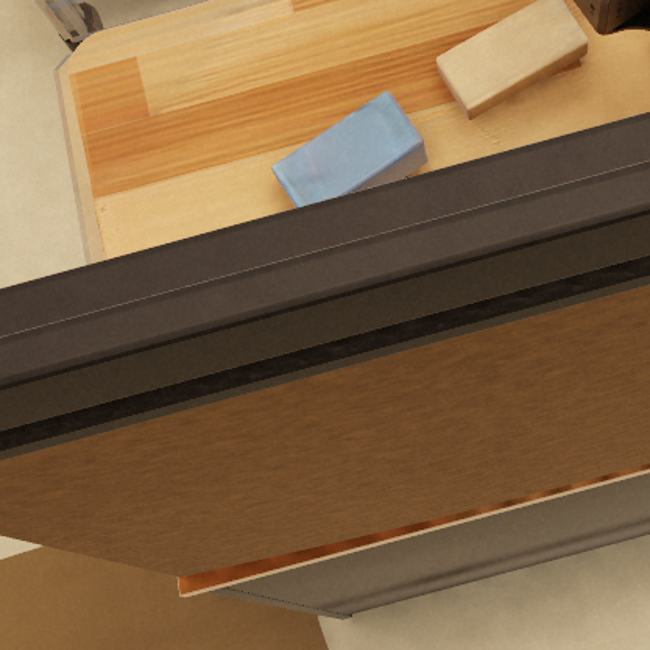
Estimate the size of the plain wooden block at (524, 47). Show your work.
Real size ≈ 6.3 cm
Edges: (450, 90), (575, 19)
Size in pixels = √((575 - 450)² + (90 - 19)²) = 144 px
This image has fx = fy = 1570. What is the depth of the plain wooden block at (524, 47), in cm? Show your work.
Depth = focal length × real size / size in pixels = 1570 × 6.3 / 144 = 68.7 cm
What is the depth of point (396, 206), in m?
0.300
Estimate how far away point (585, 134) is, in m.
0.301
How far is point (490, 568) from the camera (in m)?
1.049
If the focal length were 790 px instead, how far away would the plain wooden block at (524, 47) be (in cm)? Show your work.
Depth = focal length × real size / size in pixels = 790 × 6.3 / 144 = 34.6 cm
